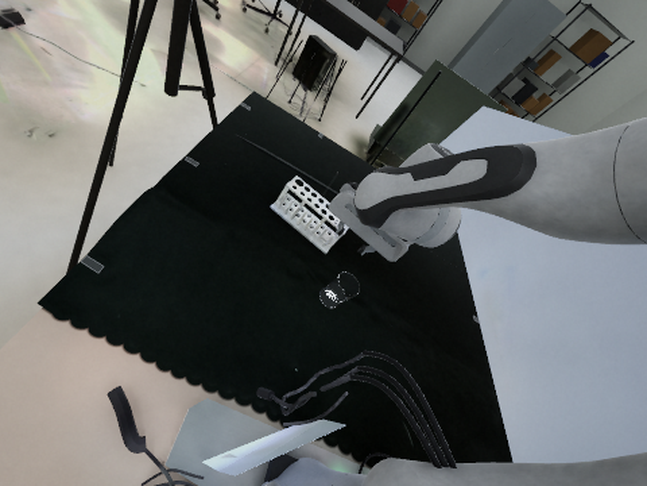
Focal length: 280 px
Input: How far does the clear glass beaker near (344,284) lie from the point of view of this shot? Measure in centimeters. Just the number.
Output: 79.1
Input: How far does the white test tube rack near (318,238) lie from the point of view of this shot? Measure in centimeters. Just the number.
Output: 88.2
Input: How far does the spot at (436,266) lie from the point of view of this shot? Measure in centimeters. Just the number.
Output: 118.1
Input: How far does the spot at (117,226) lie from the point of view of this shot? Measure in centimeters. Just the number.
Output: 58.9
